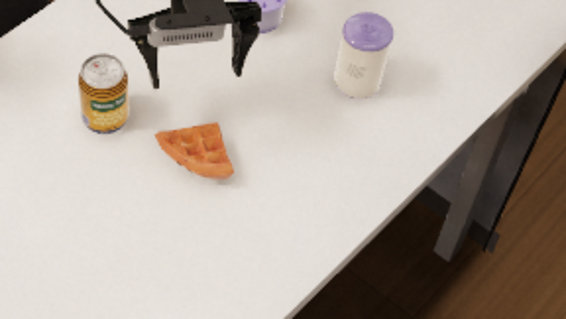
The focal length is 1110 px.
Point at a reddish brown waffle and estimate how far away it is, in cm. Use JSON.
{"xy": [213, 156], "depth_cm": 140.6}
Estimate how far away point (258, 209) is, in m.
1.399
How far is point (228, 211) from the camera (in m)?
1.396
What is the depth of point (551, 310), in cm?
217.2
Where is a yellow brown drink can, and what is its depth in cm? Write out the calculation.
Position in the image: (99, 109)
Opposite edges: (101, 53), (105, 133)
Apparent size = sqrt((105 - 101)^2 + (133 - 53)^2) = 80 px
True size: about 10.7 cm
Distance from the camera = focal length * true size / apparent size = 1110 * 10.7 / 80 = 148.5 cm
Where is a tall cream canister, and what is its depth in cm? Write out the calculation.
Position in the image: (366, 73)
Opposite edges: (336, 64), (382, 73)
Apparent size = sqrt((382 - 336)^2 + (73 - 64)^2) = 47 px
True size: about 6.3 cm
Distance from the camera = focal length * true size / apparent size = 1110 * 6.3 / 47 = 148.8 cm
